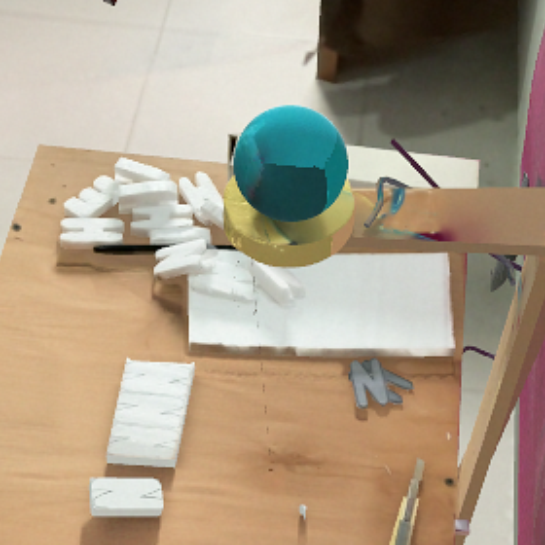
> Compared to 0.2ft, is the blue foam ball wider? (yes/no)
yes
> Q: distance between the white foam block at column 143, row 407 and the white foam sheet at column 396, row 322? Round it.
1ft
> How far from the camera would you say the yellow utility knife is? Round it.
4ft
